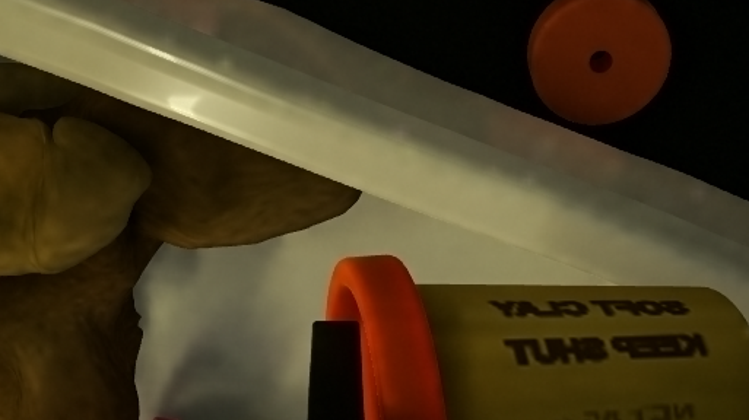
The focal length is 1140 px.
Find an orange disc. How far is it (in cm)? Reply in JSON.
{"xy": [638, 43], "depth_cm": 29.7}
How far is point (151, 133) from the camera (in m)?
0.275
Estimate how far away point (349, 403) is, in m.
0.136
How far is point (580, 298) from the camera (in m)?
0.159
